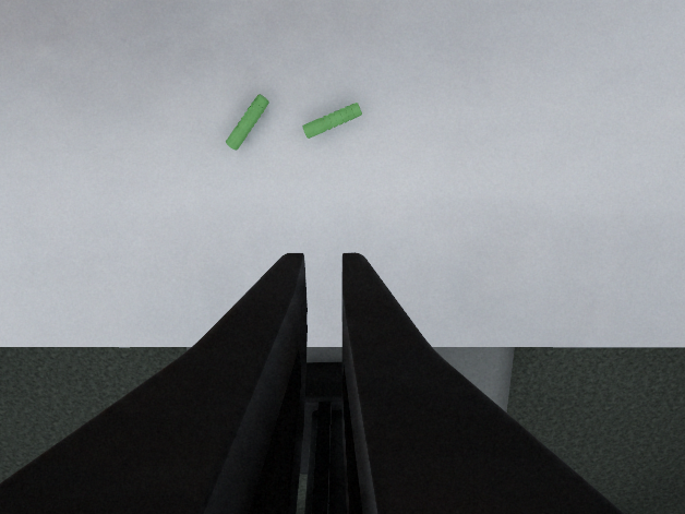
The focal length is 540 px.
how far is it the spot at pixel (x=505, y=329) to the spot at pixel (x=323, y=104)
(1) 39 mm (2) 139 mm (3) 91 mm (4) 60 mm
2
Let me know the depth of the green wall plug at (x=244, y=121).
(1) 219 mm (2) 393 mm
1
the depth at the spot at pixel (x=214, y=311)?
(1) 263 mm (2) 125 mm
1
